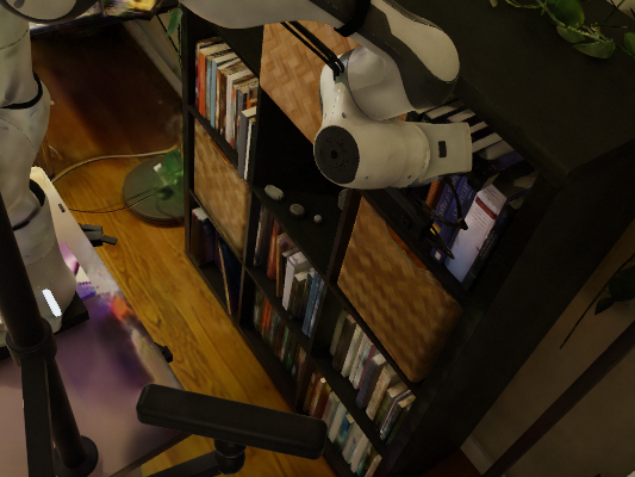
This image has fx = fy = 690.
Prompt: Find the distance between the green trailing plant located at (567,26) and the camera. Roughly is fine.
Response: 1.1 m.

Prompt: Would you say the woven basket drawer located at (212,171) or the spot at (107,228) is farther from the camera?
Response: The spot at (107,228).

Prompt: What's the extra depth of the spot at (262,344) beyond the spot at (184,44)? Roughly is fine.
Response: 0.5 m farther.

